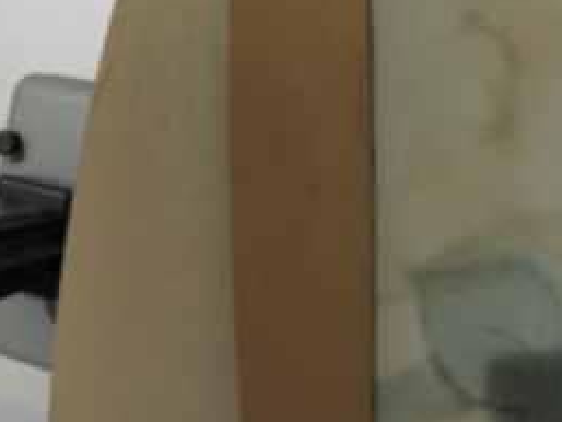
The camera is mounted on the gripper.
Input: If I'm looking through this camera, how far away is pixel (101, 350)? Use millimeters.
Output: 108 mm.
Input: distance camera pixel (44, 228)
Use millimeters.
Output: 698 mm.
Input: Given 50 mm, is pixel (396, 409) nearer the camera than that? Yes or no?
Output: No.
